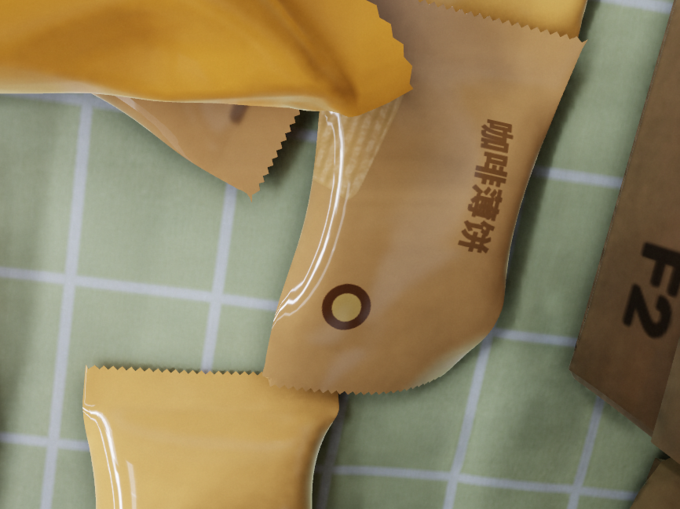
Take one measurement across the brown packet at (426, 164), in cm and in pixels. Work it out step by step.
True size ≈ 10.0 cm
Edge pixels: (360, 392), (471, 13)
Apparent size = √((471 − 360)² + (392 − 13)²) = 395 px
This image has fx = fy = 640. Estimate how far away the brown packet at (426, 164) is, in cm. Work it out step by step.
Depth = focal length × true size ÷ apparent size = 640 × 10.0 ÷ 395 = 16.2 cm
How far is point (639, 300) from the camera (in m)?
0.160
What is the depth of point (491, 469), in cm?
19.4
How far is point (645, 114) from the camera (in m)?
0.170
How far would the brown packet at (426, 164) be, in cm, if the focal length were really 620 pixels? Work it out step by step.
Depth = focal length × true size ÷ apparent size = 620 × 10.0 ÷ 395 = 15.7 cm
